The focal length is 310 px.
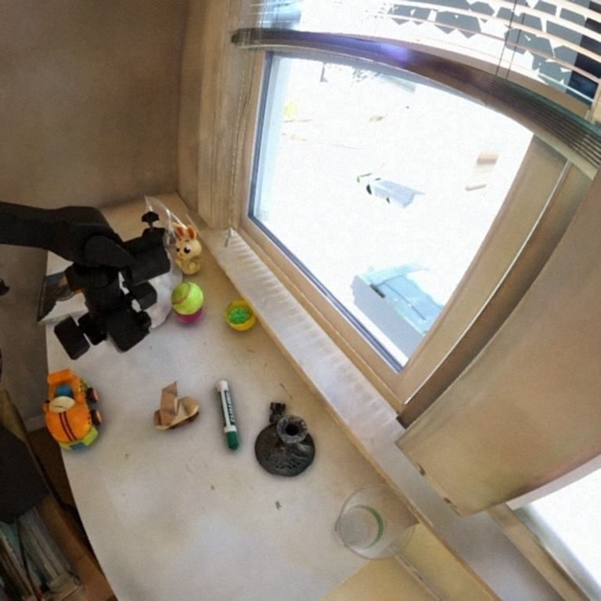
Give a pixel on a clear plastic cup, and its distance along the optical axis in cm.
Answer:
(385, 528), 31.5 cm

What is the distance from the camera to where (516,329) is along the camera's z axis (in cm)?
21.2

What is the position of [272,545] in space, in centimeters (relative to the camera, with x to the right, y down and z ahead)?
(-3.8, 33.2, 32.3)

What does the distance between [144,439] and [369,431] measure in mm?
341

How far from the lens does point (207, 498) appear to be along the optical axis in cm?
35.7

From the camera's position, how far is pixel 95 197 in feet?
2.68

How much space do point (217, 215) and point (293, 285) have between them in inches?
10.93

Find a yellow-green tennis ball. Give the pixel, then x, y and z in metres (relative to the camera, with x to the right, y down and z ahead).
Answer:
[188, 300], at (-0.204, 0.001, 0.531)

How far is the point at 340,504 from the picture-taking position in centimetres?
38.0

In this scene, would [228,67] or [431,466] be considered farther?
[228,67]

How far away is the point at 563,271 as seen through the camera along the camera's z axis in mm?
167

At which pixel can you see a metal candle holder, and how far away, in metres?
(290, 440), 0.361 metres

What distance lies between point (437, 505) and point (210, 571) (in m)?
0.32

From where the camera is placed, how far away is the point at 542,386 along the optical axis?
19.9 cm

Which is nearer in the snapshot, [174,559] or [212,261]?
[174,559]

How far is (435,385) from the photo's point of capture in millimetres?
343

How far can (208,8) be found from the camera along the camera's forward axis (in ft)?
1.58

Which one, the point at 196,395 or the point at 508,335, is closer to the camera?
the point at 508,335

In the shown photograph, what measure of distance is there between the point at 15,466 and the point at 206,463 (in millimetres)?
379

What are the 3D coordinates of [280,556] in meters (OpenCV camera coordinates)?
(-0.027, 0.345, 0.311)
